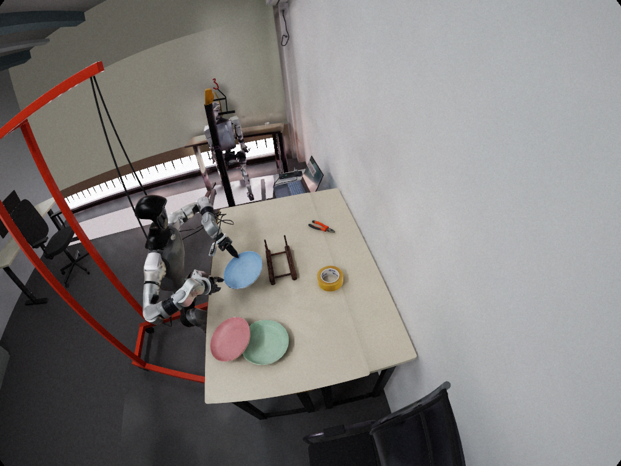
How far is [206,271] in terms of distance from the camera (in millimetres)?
2299

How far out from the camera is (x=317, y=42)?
141.5 cm

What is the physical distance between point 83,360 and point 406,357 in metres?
2.573

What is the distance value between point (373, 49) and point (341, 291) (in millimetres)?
948

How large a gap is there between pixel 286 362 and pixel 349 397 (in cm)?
81.0

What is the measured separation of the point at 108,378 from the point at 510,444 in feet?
8.078

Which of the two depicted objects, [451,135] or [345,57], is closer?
[451,135]

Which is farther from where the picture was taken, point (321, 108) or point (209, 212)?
point (321, 108)

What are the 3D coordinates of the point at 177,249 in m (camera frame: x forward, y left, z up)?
(1.029, 0.566, -0.071)

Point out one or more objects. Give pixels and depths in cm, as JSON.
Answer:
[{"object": "wooden dish rack", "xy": [294, 275], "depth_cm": 117.0}, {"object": "yellow tape roll", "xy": [326, 286], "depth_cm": 109.1}, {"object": "pink plate", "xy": [229, 334], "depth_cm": 96.4}, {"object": "blue plate", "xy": [241, 269], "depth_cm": 112.9}, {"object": "green plate", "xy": [265, 337], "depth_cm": 96.2}]

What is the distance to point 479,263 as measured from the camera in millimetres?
482

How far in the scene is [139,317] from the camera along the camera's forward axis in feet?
6.319

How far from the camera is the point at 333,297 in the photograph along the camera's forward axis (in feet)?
3.568

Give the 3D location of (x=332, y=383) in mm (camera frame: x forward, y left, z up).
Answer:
(809, -76, -516)

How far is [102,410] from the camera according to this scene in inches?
49.14

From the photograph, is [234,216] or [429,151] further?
[234,216]

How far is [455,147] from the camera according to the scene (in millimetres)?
491

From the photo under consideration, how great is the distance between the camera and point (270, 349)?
3.024 ft
